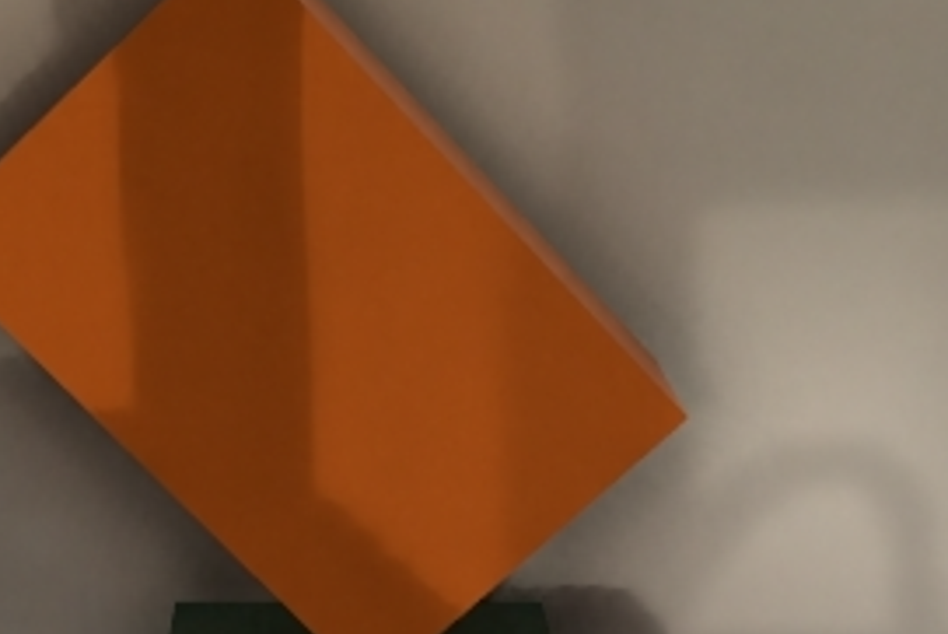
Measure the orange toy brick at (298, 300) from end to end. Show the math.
True size ≈ 2.4 cm
Edges: (82, 80), (538, 546)
Size in pixels = √((538 − 82)² + (546 − 80)²) = 652 px
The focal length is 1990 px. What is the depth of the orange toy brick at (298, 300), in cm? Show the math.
Depth = focal length × true size / size in pixels = 1990 × 2.4 / 652 = 7.3 cm
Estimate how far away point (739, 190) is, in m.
0.081
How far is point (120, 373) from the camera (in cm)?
7.3
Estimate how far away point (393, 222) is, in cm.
7.1
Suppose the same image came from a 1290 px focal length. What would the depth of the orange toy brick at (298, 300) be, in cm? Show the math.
Depth = focal length × true size / size in pixels = 1290 × 2.4 / 652 = 4.7 cm
